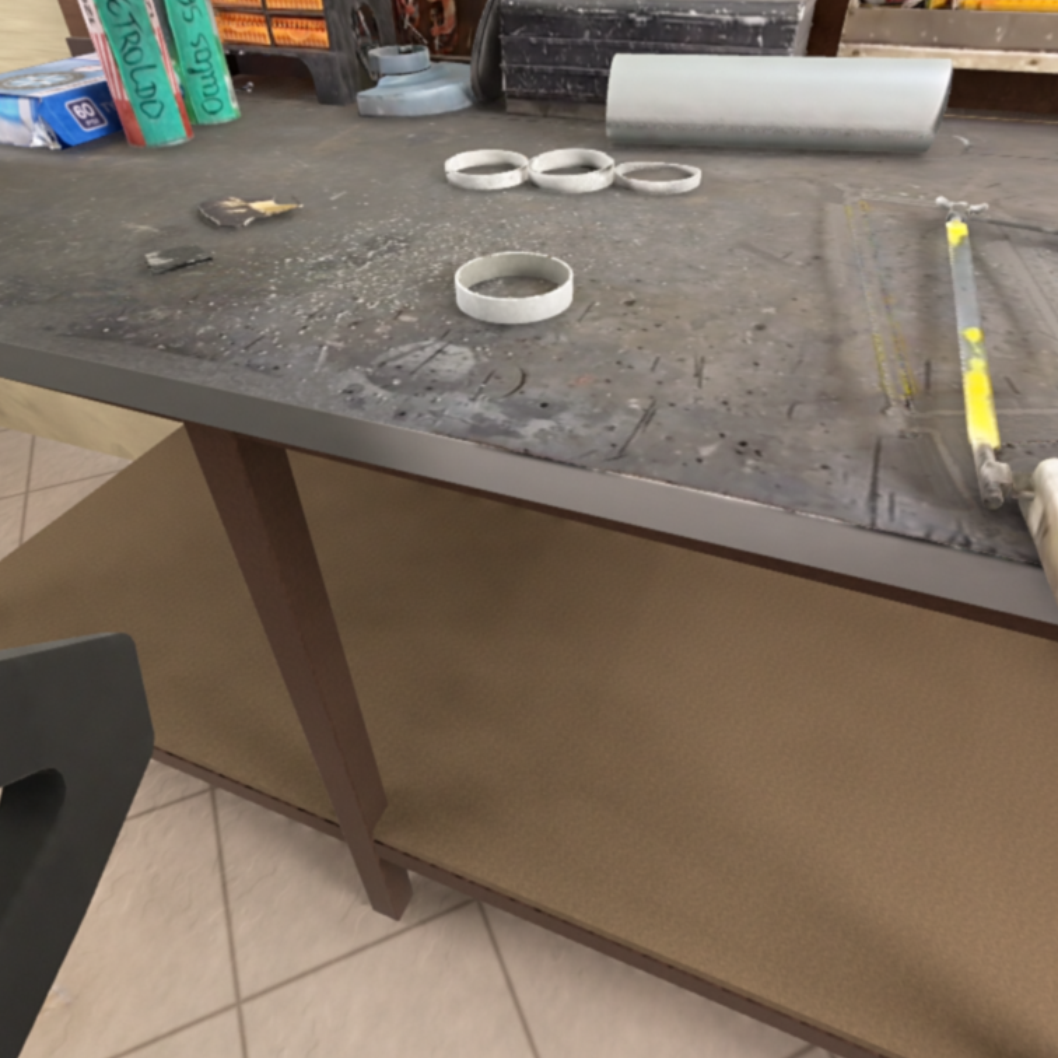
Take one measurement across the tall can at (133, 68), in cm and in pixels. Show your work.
Physical span ≈ 6.5 cm
Edge pixels: (106, 78), (169, 56)
Span in the image = sqrt((169 - 106)^2 + (78 - 56)^2) = 67 px
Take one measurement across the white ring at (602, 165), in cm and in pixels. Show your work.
Physical span ≈ 7.5 cm
Edge pixels: (527, 170), (614, 170)
Span in the image = 614 - 527 = 87 px
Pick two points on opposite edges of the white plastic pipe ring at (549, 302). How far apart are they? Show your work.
Physical span ≈ 7.2 cm
Edge pixels: (456, 287), (572, 287)
Span in the image = 572 - 456 = 116 px
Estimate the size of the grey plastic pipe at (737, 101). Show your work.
Physical span ≈ 29.7 cm
Edge pixels: (607, 98), (945, 106)
Span in the image = sqrt((945 - 607)^2 + (106 - 98)^2) = 338 px
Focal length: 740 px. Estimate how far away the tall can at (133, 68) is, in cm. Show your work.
Depth = focal length * physical span / span in the image = 740 * 6.5 / 67 = 71.8 cm
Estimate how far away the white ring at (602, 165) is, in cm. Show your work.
Depth = focal length * physical span / span in the image = 740 * 7.5 / 87 = 63.8 cm
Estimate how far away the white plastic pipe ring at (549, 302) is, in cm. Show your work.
Depth = focal length * physical span / span in the image = 740 * 7.2 / 116 = 45.9 cm
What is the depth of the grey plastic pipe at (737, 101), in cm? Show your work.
Depth = focal length * physical span / span in the image = 740 * 29.7 / 338 = 65.0 cm
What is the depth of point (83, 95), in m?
0.780
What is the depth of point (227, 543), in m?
1.275
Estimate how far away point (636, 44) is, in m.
0.751
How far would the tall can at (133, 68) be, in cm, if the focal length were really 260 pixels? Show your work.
Depth = focal length * physical span / span in the image = 260 * 6.5 / 67 = 25.2 cm
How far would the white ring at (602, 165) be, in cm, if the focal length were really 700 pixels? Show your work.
Depth = focal length * physical span / span in the image = 700 * 7.5 / 87 = 60.3 cm
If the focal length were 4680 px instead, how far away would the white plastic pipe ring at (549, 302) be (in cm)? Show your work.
Depth = focal length * physical span / span in the image = 4680 * 7.2 / 116 = 290.5 cm
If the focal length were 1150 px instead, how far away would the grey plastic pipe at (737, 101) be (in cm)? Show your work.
Depth = focal length * physical span / span in the image = 1150 * 29.7 / 338 = 101.1 cm
